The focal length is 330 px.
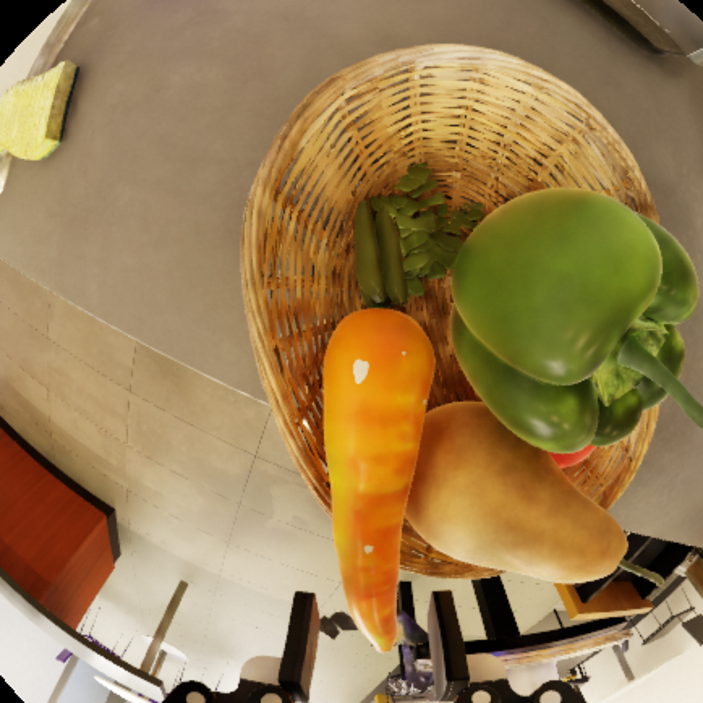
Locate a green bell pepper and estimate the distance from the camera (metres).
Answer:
(535, 318), 0.066 metres

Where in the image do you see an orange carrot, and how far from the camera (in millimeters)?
[360, 425], 98 millimeters

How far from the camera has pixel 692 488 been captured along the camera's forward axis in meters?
0.178

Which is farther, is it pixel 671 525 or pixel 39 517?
pixel 39 517

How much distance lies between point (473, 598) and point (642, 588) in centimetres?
139.6

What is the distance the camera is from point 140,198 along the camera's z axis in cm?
14.6

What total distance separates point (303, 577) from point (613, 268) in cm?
179.6

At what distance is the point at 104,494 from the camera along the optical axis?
135.8 cm

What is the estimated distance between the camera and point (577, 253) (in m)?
0.059

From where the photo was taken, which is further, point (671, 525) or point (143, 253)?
point (671, 525)

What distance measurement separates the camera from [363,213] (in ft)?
0.391

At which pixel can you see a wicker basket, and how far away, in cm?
(264, 240), 9.9 cm

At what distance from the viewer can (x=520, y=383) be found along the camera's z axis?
79mm

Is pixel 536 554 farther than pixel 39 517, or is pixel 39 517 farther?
pixel 39 517

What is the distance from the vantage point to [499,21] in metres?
0.105

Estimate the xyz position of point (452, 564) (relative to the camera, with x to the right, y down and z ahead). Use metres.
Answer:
(0.049, 0.104, 0.133)

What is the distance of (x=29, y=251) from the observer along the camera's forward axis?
0.512ft

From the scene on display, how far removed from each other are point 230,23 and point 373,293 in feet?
0.607

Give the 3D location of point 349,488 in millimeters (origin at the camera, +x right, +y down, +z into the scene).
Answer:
(-1, 43, 99)

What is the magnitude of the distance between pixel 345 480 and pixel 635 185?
0.148m
